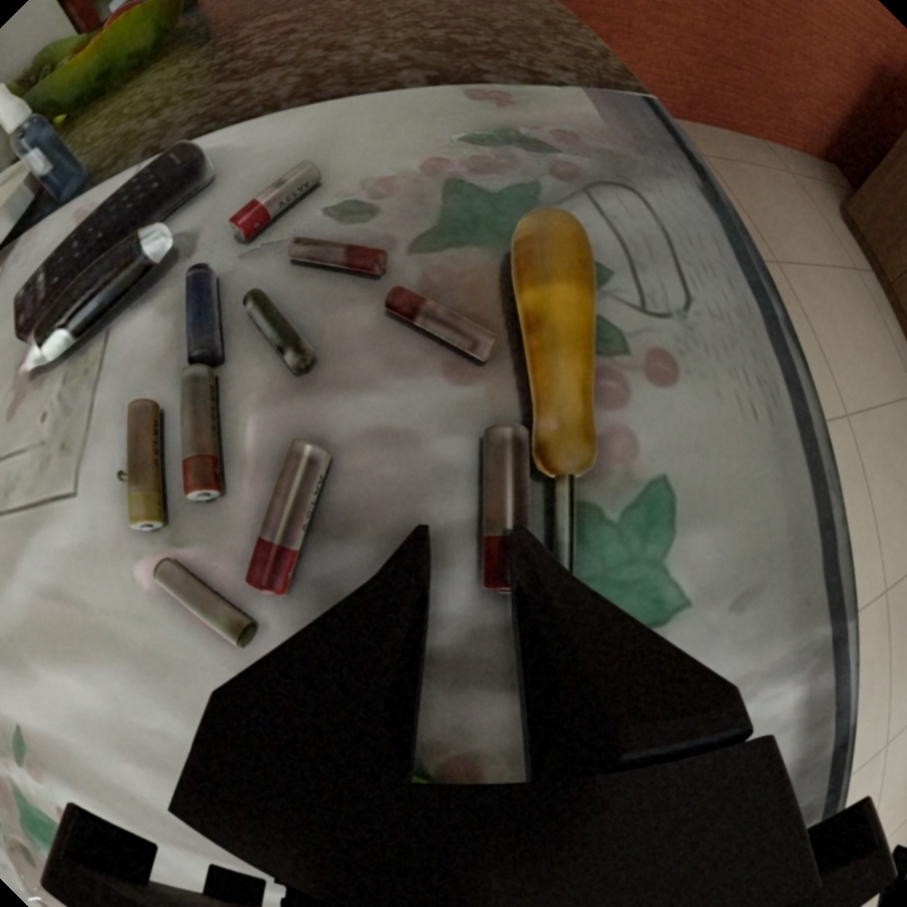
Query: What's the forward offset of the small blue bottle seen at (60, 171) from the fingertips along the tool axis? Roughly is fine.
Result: 17 cm
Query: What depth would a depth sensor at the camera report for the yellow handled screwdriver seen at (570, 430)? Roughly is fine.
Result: 12 cm
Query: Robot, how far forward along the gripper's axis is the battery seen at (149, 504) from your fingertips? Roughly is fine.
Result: 1 cm
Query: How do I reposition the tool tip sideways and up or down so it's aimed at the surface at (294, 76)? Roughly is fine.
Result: left: 13 cm / up: 22 cm
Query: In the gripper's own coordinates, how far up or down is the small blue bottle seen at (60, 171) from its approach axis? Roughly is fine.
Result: up: 18 cm
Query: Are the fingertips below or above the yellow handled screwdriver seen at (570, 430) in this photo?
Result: below
